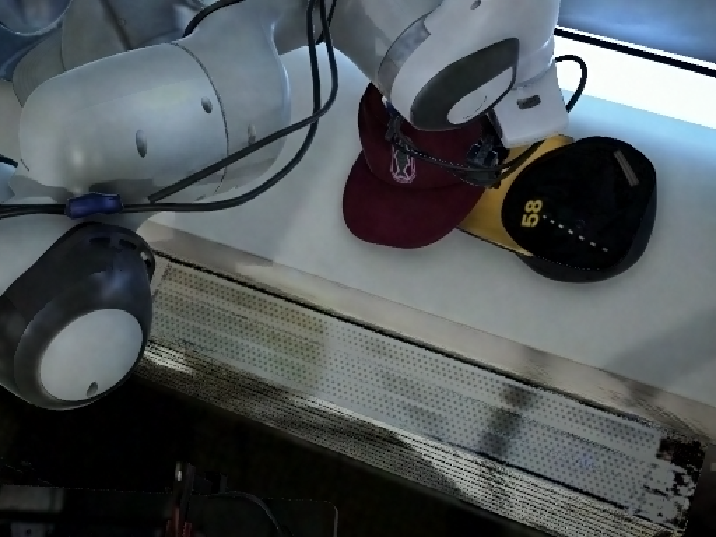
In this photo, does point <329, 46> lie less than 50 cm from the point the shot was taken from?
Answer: No
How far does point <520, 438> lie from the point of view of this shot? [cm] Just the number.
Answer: 121.6
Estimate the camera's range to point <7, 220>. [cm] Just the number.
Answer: 58.0
